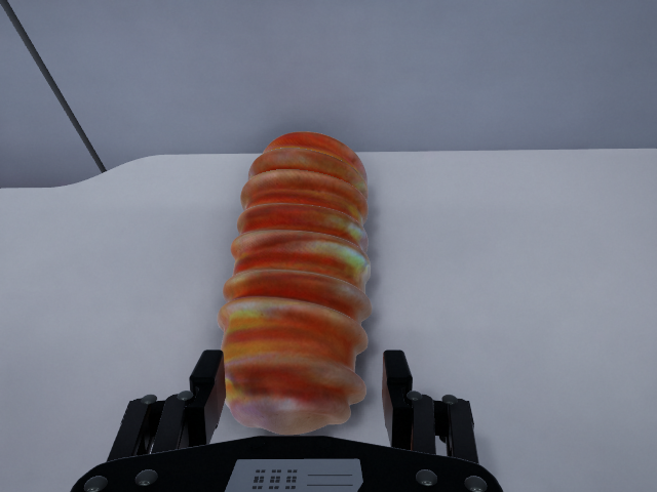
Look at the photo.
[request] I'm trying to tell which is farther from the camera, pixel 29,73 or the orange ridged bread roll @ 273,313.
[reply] That's pixel 29,73.
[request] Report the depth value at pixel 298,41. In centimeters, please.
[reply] Around 25.3 centimeters.
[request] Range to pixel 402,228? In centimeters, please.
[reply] Roughly 28.5 centimeters.
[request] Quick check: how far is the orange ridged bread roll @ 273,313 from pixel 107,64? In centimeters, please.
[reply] ~15.7 centimeters
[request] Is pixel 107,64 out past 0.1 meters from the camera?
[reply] Yep
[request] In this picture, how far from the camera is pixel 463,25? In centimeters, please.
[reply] 24.4 centimeters, roughly.
